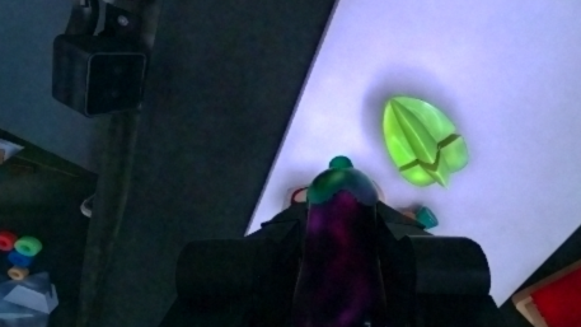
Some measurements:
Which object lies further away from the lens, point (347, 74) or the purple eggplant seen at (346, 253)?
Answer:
point (347, 74)
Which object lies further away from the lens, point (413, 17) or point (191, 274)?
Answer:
point (413, 17)
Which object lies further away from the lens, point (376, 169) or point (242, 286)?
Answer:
point (376, 169)
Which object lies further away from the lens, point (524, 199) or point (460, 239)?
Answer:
point (524, 199)
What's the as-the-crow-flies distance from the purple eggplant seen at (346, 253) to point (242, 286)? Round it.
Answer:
4 cm
